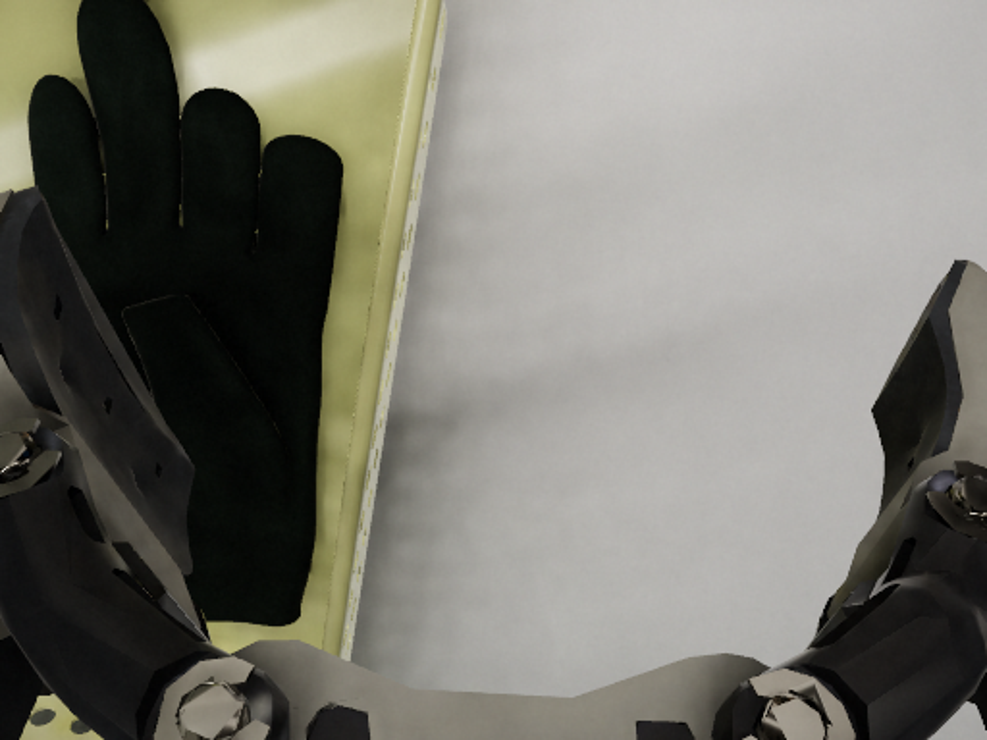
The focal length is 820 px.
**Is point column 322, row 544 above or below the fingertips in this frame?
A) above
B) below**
B) below

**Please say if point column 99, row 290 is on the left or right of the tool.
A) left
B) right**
A) left

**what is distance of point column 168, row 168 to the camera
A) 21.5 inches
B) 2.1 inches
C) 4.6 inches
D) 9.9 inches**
D) 9.9 inches

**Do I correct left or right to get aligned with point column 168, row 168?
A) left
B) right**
A) left

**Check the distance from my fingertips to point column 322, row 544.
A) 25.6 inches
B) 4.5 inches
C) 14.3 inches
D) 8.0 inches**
D) 8.0 inches

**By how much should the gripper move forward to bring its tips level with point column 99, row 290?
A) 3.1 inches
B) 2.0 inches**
A) 3.1 inches

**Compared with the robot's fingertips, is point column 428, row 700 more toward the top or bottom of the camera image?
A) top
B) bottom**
B) bottom

